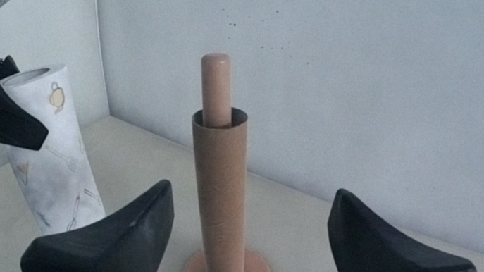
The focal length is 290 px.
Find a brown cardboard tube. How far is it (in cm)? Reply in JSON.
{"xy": [218, 165], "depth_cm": 25.0}
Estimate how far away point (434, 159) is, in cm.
40.7
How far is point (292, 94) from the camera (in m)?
0.510
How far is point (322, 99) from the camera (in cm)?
48.2
